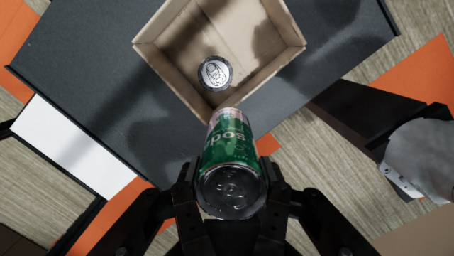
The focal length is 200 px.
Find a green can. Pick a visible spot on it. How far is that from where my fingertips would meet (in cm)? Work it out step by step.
Where the fingertips would meet: pixel (230, 167), depth ≈ 17.4 cm
Green can: pixel (225, 166), depth ≈ 13.8 cm
Forward = object depth - fingertip depth = 13.8 - 17.4 = -3.6 cm
Right of the fingertips ≈ -0.4 cm
Down from the fingertips ≈ -0.8 cm
Straight-line distance = √(forward² + right² + down²) = √((-3.6)² + (-0.4)² + (-0.8)²) = 3.7 cm
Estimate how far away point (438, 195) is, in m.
0.388
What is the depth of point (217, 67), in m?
0.291
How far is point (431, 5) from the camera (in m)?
0.967
